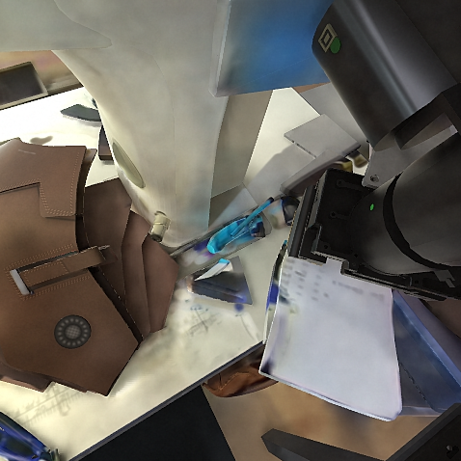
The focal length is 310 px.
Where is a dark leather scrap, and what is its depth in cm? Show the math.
Location: (231, 289)
Edges: (197, 294), (245, 279)
Span in pixels = √((245 - 197)² + (294 - 279)²) = 50 px
Physical span ≈ 6.3 cm
Depth = focal length · physical span / span in pixels = 310 · 6.3 / 50 = 39.1 cm
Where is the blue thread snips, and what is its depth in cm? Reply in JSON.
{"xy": [5, 444], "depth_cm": 29.9}
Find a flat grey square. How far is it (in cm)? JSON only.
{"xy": [316, 136], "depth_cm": 52.6}
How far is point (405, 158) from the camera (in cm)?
20.9
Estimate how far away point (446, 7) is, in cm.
10.2
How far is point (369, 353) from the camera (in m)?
0.248
